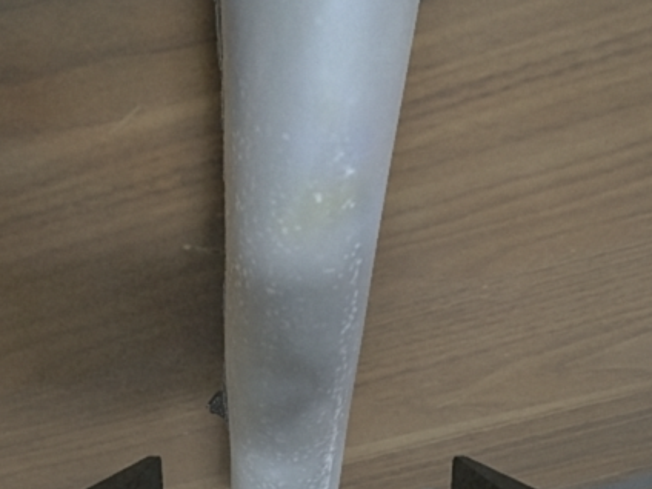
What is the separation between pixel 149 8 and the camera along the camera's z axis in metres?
0.15

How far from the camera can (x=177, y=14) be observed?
151mm

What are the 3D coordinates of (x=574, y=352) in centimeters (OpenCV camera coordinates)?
(10.3, 4.5, 24.2)

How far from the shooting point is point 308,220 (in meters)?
0.14

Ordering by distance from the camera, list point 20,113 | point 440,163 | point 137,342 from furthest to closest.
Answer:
point 137,342, point 440,163, point 20,113

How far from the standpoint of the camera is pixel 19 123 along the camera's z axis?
6.41 inches

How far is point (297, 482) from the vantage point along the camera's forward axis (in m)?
0.20

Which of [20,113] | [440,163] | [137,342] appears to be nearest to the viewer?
[20,113]

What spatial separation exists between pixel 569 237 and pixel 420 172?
2.52 inches

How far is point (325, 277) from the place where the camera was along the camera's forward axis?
0.490 ft

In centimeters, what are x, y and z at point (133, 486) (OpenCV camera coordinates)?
(-3.5, 4.4, 10.0)

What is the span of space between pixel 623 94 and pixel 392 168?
7.4 cm

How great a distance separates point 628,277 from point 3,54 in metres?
0.23

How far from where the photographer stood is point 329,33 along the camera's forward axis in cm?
11.5

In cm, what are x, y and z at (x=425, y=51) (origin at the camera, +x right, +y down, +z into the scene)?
(2.9, -5.7, 16.5)

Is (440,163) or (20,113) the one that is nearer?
(20,113)

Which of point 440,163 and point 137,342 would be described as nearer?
point 440,163

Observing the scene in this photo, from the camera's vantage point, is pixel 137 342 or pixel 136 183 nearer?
pixel 136 183

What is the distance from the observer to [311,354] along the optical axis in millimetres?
164

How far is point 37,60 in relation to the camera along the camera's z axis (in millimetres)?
154

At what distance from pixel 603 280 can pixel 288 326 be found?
0.436 feet

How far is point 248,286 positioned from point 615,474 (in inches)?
9.41
